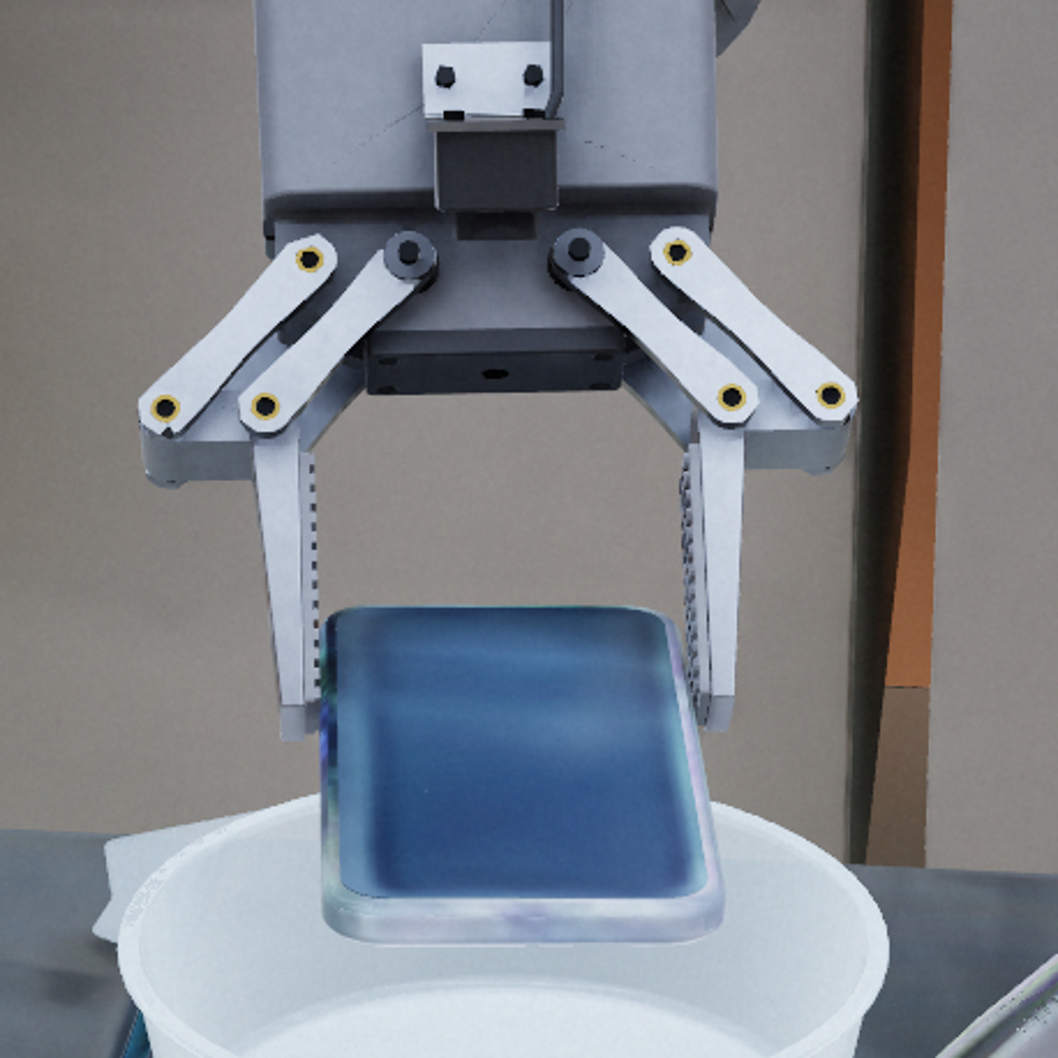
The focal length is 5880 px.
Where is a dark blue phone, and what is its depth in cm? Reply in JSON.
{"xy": [513, 805], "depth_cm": 113.3}
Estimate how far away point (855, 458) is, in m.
2.49
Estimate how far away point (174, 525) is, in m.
2.53
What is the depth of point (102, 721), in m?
2.57
